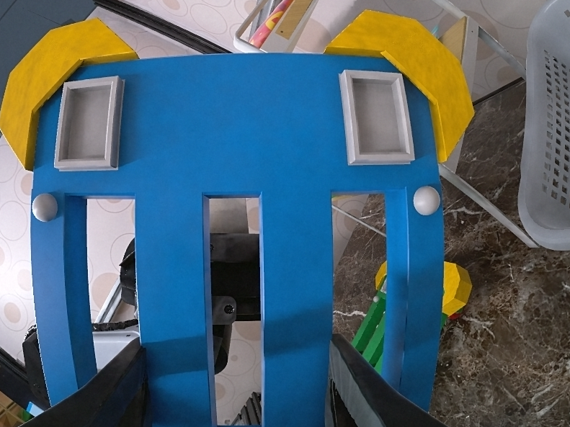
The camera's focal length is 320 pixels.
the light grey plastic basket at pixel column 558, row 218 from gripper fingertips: 26.1 cm
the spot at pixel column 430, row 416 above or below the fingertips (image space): below
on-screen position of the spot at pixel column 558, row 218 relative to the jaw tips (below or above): above
